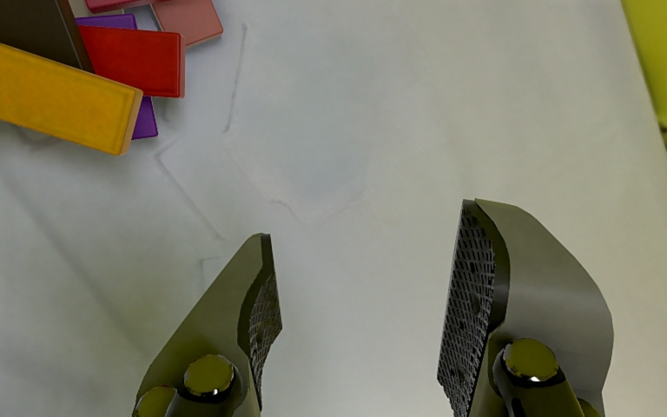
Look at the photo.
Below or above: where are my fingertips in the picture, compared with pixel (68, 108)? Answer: below
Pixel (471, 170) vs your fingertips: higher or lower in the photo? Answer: higher
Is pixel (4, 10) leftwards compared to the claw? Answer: yes
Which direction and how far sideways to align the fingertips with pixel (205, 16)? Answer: 8.1 cm left
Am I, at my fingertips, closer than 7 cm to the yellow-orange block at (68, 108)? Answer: no
